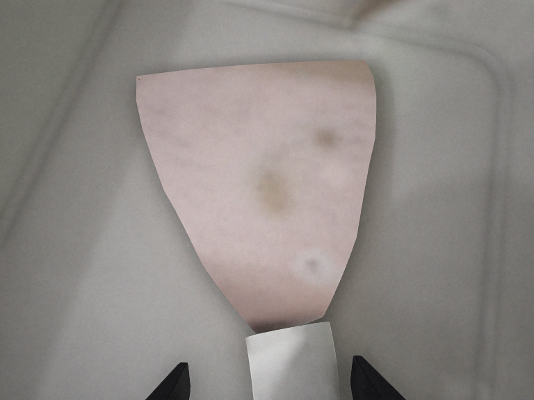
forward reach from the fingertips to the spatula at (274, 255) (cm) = 3.1
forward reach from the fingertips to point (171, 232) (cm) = 5.4
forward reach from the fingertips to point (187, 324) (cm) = 2.9
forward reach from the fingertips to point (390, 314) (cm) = 3.2
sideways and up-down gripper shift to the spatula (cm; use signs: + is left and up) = -0.2, 3.2
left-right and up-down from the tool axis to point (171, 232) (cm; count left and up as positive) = 4.9, 3.1
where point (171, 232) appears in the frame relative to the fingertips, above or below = above
